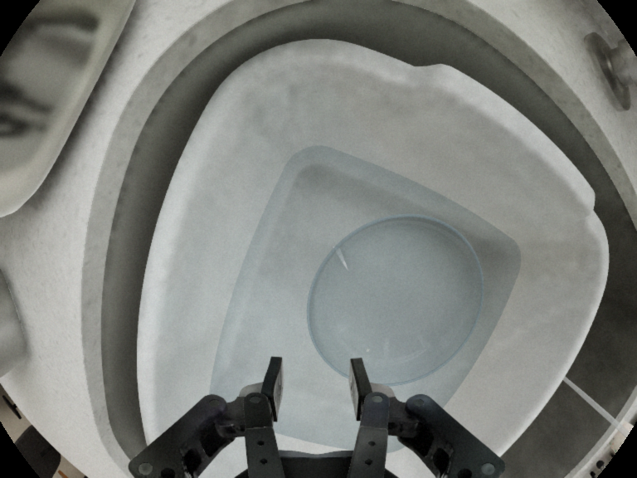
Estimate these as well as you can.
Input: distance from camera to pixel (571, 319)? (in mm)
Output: 128mm.
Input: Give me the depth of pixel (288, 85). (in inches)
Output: 4.1in.
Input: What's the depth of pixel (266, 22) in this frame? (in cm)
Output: 8.0cm.
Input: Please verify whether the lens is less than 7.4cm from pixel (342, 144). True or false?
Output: False.
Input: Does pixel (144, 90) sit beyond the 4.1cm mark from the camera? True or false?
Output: True.
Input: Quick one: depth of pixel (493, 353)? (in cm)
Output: 20.4cm.
